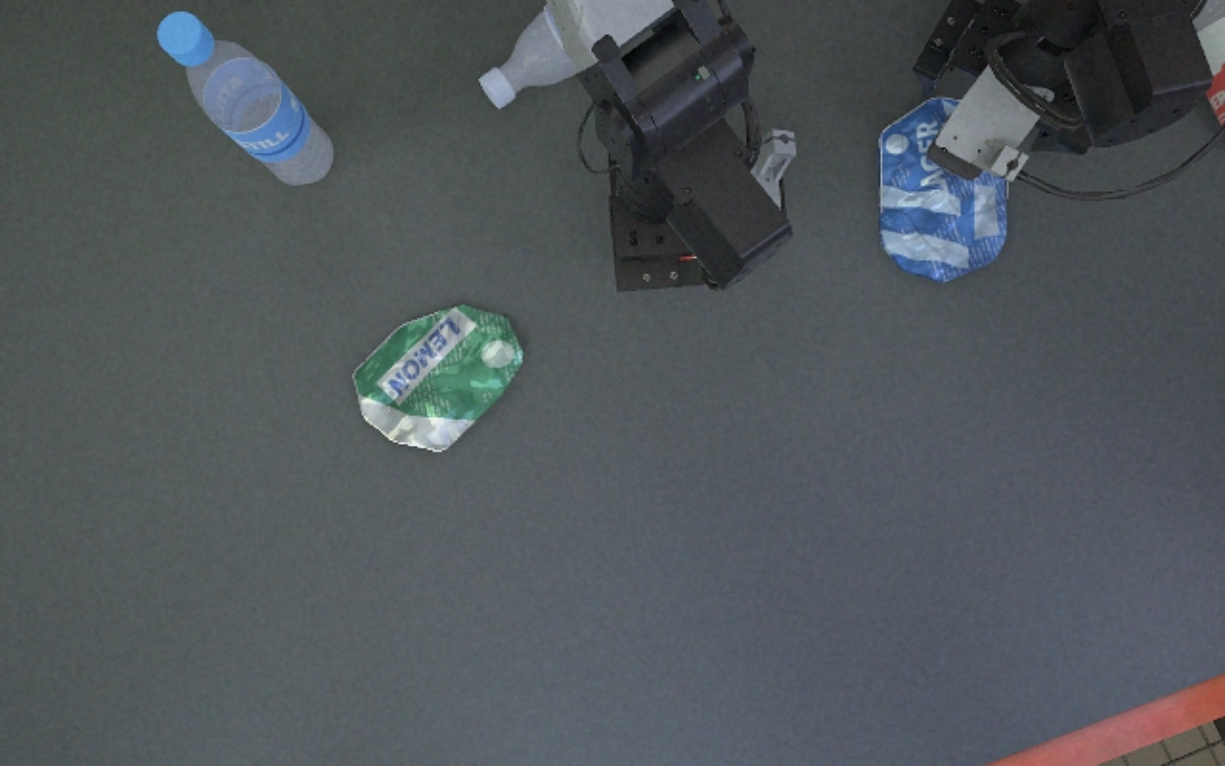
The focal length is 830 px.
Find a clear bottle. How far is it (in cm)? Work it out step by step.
Pixel: (268, 106)
Edge pixels: (216, 125), (271, 70)
Apparent size = √((271 - 216)² + (125 - 70)²) = 78 px
True size ≈ 5.8 cm
Depth = focal length × true size / apparent size = 830 × 5.8 / 78 = 61.7 cm
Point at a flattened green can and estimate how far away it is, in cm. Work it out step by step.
Pixel: (460, 353)
Edge pixels: (380, 430), (497, 314)
Apparent size = √((497 - 380)² + (430 - 314)²) = 165 px
True size ≈ 14.0 cm
Depth = focal length × true size / apparent size = 830 × 14.0 / 165 = 70.4 cm
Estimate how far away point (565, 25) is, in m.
0.432
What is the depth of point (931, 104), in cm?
72.8
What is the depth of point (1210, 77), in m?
0.480
